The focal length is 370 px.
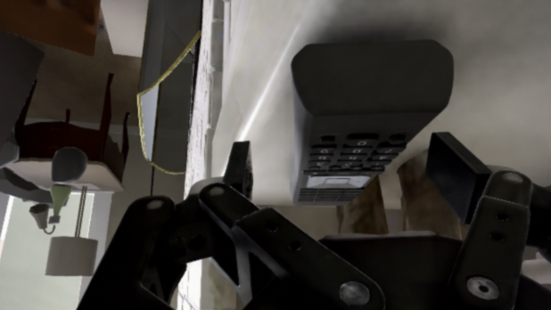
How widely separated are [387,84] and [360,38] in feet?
0.078

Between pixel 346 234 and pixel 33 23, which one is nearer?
pixel 346 234

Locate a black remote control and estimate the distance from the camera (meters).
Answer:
[349, 145], 0.141 meters

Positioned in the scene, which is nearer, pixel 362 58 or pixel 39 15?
pixel 362 58

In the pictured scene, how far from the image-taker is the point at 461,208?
133mm

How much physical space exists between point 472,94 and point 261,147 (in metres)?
0.118

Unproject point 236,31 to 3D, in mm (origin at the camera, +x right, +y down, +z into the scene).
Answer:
(-33, -105, 312)

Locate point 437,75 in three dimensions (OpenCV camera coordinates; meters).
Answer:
(0.051, -0.025, 0.117)

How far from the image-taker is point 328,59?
11.9 centimetres

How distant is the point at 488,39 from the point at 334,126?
65 mm

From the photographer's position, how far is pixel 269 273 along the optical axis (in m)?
0.103

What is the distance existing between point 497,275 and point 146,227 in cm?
8.5

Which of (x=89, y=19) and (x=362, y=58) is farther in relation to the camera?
(x=89, y=19)

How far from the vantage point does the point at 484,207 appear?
0.314 feet

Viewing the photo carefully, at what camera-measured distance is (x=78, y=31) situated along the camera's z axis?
1.500 metres

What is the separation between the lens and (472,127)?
8.17 inches

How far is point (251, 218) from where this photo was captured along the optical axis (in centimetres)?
9.5

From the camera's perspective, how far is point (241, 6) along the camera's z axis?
0.294 meters
